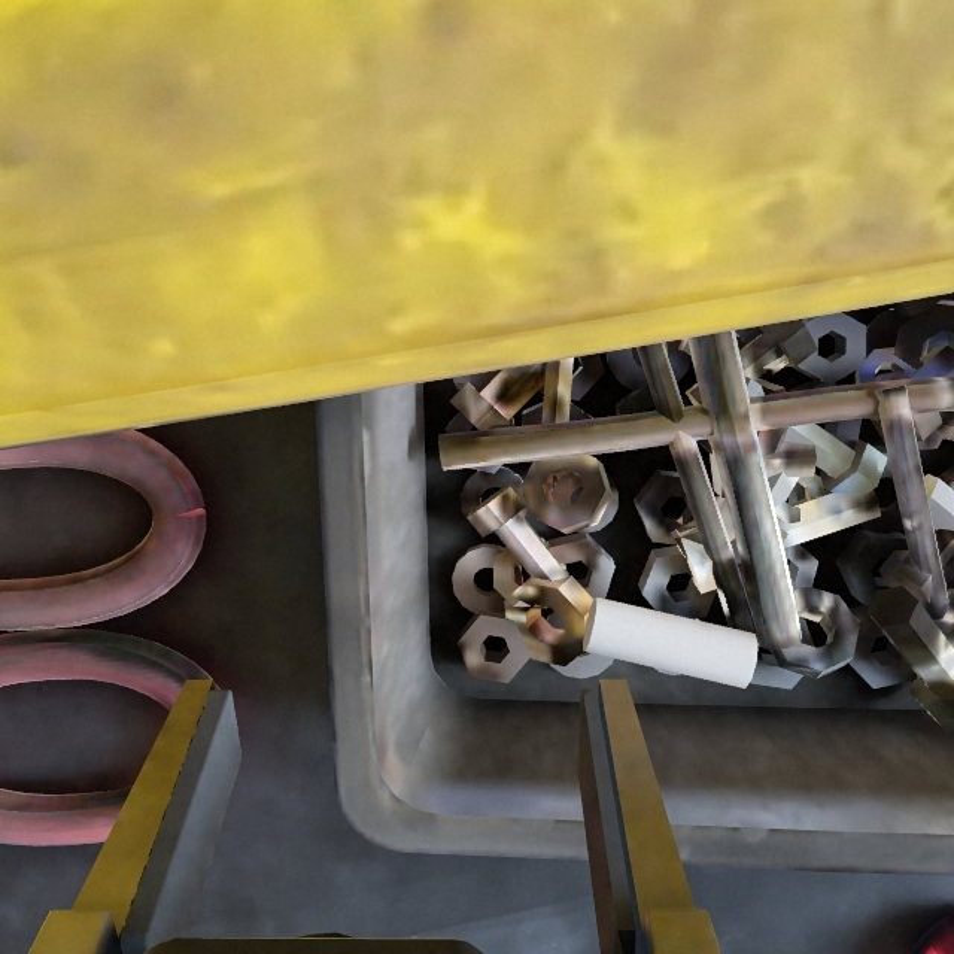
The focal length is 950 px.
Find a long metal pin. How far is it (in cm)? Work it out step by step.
Location: (640, 431)
Edge pixels: (439, 453), (713, 421)
Size in the image = √((713 − 439)² + (453 − 421)²) = 276 px
Real size ≈ 5.9 cm
Distance = focal length × real size / size in the image = 950 × 5.9 / 276 = 20.3 cm
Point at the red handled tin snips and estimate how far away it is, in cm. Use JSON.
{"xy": [93, 649], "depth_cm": 23.7}
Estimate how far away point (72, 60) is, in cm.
9.6
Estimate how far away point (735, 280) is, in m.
0.113
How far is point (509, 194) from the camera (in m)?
0.100
